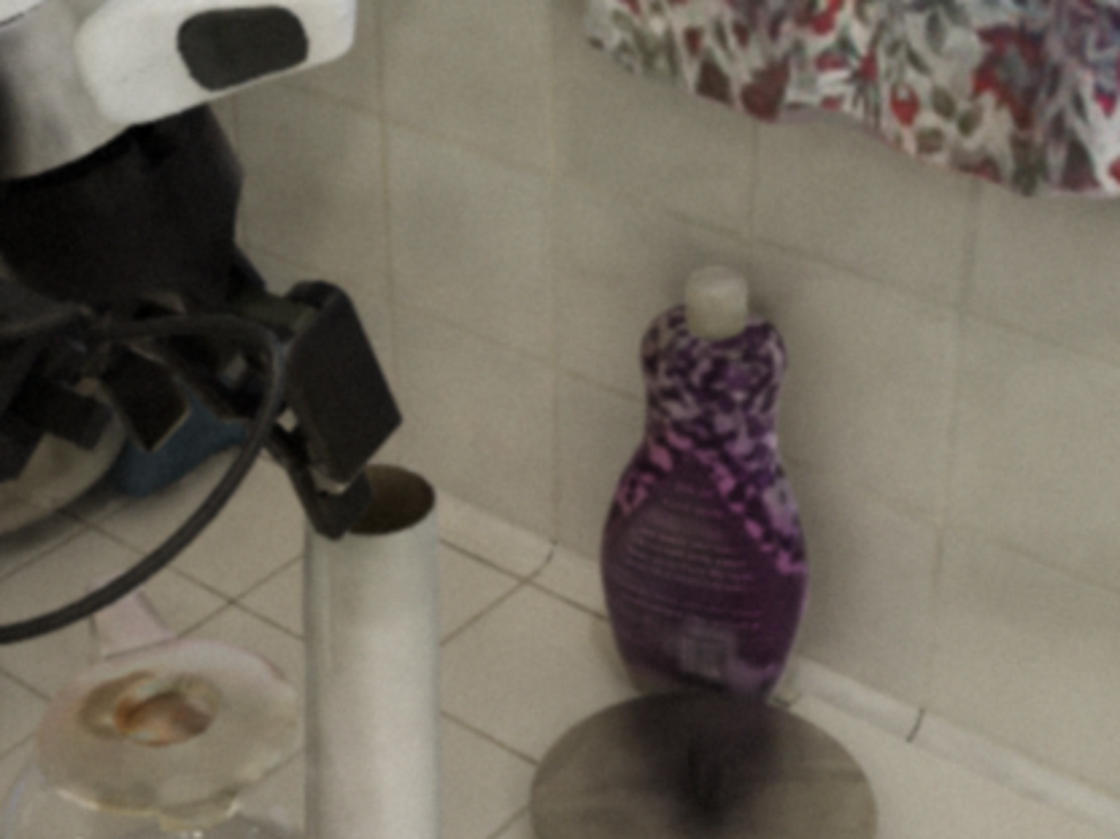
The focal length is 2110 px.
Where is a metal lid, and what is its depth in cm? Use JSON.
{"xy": [765, 799], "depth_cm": 95.5}
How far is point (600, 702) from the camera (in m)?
1.050
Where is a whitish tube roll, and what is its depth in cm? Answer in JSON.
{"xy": [362, 624], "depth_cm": 71.2}
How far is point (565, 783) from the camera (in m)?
0.964
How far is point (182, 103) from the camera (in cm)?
53.3
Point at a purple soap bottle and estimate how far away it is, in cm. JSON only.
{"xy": [703, 468], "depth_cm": 97.5}
